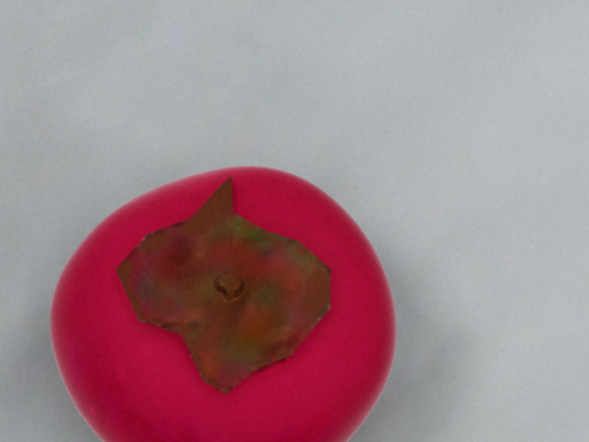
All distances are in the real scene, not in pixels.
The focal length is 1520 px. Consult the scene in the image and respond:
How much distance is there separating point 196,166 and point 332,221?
7.8 cm

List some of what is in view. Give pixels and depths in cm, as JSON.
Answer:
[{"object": "red persimmon", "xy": [206, 286], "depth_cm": 35.2}]

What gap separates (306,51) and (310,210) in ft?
0.31

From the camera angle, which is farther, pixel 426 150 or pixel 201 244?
pixel 426 150

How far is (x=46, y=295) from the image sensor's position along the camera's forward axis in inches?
16.33

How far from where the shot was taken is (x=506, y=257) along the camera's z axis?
430mm

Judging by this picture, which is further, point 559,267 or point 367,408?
point 559,267

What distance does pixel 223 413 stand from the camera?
34.6 centimetres

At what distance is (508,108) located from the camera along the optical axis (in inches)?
17.57

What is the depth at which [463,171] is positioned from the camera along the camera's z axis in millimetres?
438

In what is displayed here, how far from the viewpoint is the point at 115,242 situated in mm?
360

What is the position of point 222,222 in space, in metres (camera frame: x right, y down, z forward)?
(-0.017, 0.000, 0.357)

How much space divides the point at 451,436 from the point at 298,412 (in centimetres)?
7.5

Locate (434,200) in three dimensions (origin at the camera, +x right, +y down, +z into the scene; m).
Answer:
(0.040, -0.006, 0.434)

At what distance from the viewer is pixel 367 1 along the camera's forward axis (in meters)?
0.45

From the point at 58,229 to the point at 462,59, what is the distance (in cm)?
12.9

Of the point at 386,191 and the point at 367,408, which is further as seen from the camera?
the point at 386,191

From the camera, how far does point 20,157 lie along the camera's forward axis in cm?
42.8
